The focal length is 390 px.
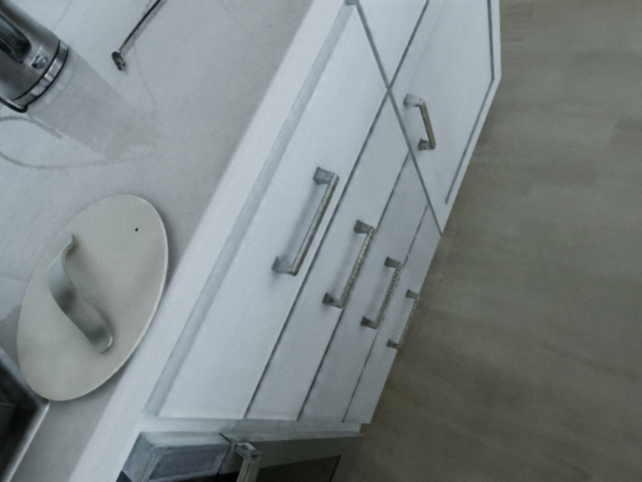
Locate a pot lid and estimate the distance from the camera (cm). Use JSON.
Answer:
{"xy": [99, 293], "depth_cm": 34.0}

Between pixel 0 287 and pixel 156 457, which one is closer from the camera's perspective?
pixel 156 457

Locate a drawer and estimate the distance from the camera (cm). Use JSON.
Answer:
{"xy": [362, 411], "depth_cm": 92.1}

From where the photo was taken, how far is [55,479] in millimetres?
294

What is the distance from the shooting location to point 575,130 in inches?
47.81

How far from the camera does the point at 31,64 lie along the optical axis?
57.6cm

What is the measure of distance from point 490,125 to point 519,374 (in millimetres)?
769

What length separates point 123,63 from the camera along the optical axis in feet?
1.702

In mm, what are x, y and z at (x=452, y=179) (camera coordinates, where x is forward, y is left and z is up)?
(1103, -352, 167)

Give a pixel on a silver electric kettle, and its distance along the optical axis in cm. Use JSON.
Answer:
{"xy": [3, 53], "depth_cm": 54.8}

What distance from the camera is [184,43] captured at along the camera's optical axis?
0.477 m

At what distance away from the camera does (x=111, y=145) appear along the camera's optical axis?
0.455 meters

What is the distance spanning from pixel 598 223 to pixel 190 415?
1.123 m

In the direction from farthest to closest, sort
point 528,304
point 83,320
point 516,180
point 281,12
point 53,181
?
point 516,180 > point 528,304 > point 53,181 > point 281,12 > point 83,320

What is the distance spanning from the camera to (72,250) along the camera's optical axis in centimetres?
38.4

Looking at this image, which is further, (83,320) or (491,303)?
(491,303)

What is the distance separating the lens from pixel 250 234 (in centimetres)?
42.7

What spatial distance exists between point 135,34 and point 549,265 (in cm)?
109.6

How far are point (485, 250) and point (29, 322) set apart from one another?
1.114 m

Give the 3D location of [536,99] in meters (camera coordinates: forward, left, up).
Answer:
(1.300, -0.667, 0.444)
